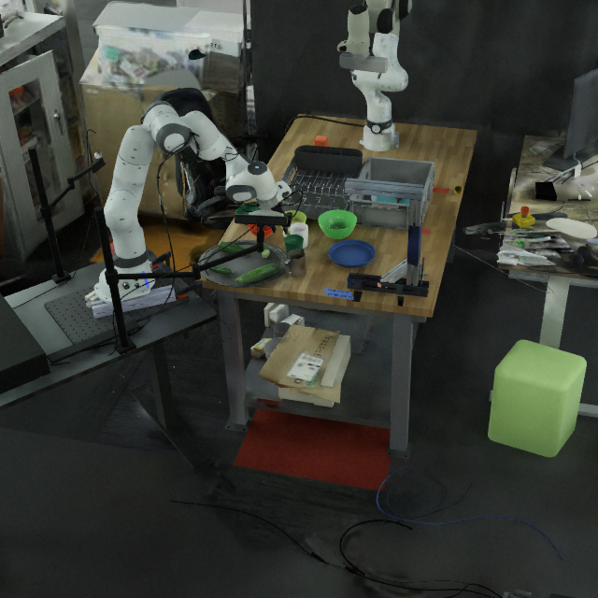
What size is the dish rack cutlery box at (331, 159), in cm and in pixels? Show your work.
Actual size ≈ 29.9 cm
Edges: (295, 156), (362, 162)
Size in pixels = √((362 - 295)² + (162 - 156)²) = 67 px
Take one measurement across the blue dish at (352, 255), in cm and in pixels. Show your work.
Actual size ≈ 18.5 cm
Edges: (328, 253), (375, 253)
Size in pixels = 375 - 328 = 47 px
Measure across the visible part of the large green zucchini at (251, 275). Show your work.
Actual size ≈ 18.5 cm
Edges: (236, 282), (279, 265)
Size in pixels = √((279 - 236)² + (282 - 265)²) = 46 px
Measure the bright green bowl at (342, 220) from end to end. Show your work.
Actual size ≈ 14.8 cm
Edges: (319, 224), (355, 224)
Size in pixels = 355 - 319 = 36 px
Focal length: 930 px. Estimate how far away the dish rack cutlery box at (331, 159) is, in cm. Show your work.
Distance from the camera = focal length · actual size / size in pixels = 930 · 29.9 / 67 = 415.0 cm
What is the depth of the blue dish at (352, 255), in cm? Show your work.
Distance from the camera = focal length · actual size / size in pixels = 930 · 18.5 / 47 = 366.1 cm
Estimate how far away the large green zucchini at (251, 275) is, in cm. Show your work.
Distance from the camera = focal length · actual size / size in pixels = 930 · 18.5 / 46 = 374.0 cm
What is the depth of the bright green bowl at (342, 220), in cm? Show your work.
Distance from the camera = focal length · actual size / size in pixels = 930 · 14.8 / 36 = 382.3 cm
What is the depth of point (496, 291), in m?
4.74
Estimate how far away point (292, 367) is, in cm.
387.9
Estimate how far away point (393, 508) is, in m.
3.60
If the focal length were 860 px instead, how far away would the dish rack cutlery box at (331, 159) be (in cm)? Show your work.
Distance from the camera = focal length · actual size / size in pixels = 860 · 29.9 / 67 = 383.8 cm
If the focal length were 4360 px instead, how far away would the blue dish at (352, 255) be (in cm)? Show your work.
Distance from the camera = focal length · actual size / size in pixels = 4360 · 18.5 / 47 = 1716.2 cm
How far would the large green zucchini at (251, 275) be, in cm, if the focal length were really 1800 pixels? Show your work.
Distance from the camera = focal length · actual size / size in pixels = 1800 · 18.5 / 46 = 723.9 cm
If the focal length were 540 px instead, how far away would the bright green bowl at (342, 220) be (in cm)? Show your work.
Distance from the camera = focal length · actual size / size in pixels = 540 · 14.8 / 36 = 222.0 cm
